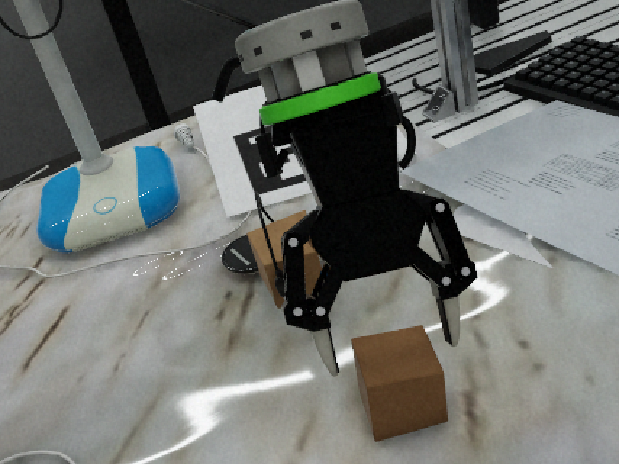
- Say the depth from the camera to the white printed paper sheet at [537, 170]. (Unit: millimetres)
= 819
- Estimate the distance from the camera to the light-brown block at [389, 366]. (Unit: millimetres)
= 592
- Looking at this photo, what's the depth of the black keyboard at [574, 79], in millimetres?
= 945
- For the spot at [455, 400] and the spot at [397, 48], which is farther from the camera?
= spot at [397, 48]
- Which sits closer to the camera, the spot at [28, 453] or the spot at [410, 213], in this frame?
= spot at [410, 213]
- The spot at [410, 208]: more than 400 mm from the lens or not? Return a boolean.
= true
